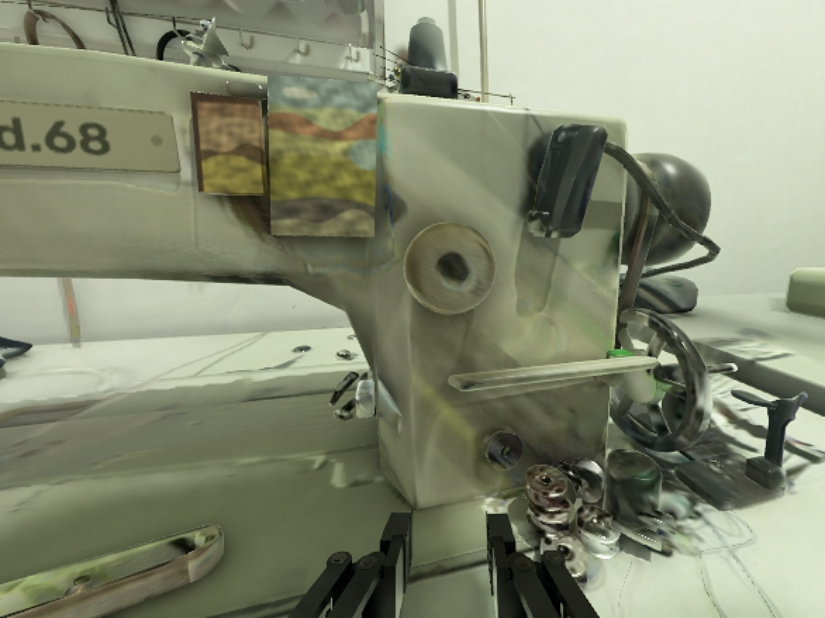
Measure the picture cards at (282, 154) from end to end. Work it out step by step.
Actual size ≈ 6.9 cm
Endpoints: (281, 234), (284, 76)
Size in the image = √((284 - 281)² + (234 - 76)²) = 158 px
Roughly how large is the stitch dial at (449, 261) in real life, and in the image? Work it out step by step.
Actual size ≈ 4.1 cm
Endpoints: (449, 222), (449, 313)
Size in the image = 313 - 222 = 91 px
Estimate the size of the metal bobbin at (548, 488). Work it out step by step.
Actual size ≈ 2.2 cm
Endpoints: (525, 488), (567, 488)
Size in the image = 567 - 525 = 42 px
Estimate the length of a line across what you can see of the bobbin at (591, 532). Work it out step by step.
Actual size ≈ 2.2 cm
Endpoints: (574, 532), (620, 532)
Size in the image = 620 - 574 = 46 px
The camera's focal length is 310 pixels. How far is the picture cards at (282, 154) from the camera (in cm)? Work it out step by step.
Distance from the camera = focal length · actual size / size in the image = 310 · 6.9 / 158 = 13.5 cm
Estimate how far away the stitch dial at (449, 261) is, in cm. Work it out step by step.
Distance from the camera = focal length · actual size / size in the image = 310 · 4.1 / 91 = 14.0 cm
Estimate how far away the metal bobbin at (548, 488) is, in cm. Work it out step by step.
Distance from the camera = focal length · actual size / size in the image = 310 · 2.2 / 42 = 16.2 cm
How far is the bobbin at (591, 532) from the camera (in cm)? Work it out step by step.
Distance from the camera = focal length · actual size / size in the image = 310 · 2.2 / 46 = 14.8 cm
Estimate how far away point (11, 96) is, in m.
0.12
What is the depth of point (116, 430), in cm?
23.7
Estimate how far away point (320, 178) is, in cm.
14.4
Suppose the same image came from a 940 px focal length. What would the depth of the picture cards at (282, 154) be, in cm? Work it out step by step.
Distance from the camera = focal length · actual size / size in the image = 940 · 6.9 / 158 = 41.1 cm
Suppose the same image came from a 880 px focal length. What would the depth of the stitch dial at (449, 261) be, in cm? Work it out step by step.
Distance from the camera = focal length · actual size / size in the image = 880 · 4.1 / 91 = 39.6 cm
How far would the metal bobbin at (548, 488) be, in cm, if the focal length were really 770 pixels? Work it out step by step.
Distance from the camera = focal length · actual size / size in the image = 770 · 2.2 / 42 = 40.3 cm
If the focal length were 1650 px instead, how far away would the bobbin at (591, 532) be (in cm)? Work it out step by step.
Distance from the camera = focal length · actual size / size in the image = 1650 · 2.2 / 46 = 78.9 cm
